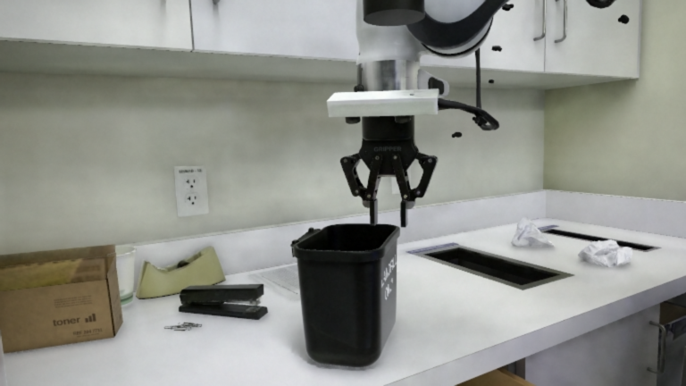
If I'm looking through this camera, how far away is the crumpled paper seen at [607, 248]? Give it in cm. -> 103.6
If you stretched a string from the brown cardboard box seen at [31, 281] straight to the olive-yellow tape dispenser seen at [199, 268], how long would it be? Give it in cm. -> 33.0
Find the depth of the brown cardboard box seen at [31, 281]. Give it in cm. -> 68.7
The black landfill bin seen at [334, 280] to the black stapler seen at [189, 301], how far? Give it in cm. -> 38.0
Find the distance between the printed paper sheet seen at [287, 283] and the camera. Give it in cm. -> 97.6
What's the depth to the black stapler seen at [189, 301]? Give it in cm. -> 83.2
